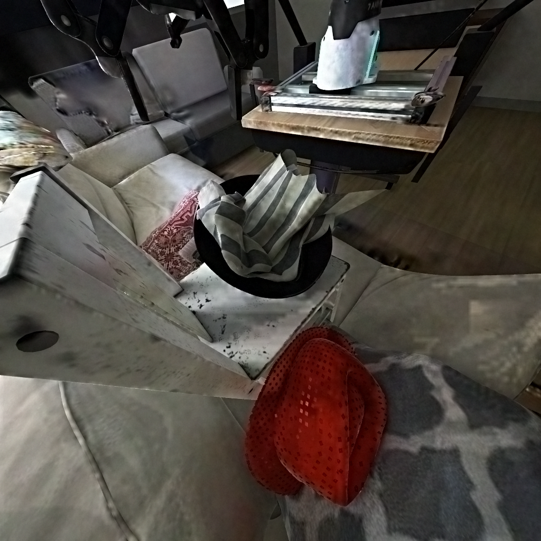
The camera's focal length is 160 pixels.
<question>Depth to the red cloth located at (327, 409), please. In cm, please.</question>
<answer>In camera coordinates, the red cloth located at (327, 409) has a depth of 21.0 cm.</answer>
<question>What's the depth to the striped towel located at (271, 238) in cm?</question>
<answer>The picture puts the striped towel located at (271, 238) at a depth of 26.2 cm.</answer>
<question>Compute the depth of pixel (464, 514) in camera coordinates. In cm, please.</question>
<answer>The camera is separated from pixel (464, 514) by 16.9 cm.</answer>
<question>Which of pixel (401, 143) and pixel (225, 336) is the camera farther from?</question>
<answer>Comparing how far pixel (401, 143) and pixel (225, 336) are from the camera, the farther is pixel (401, 143).</answer>
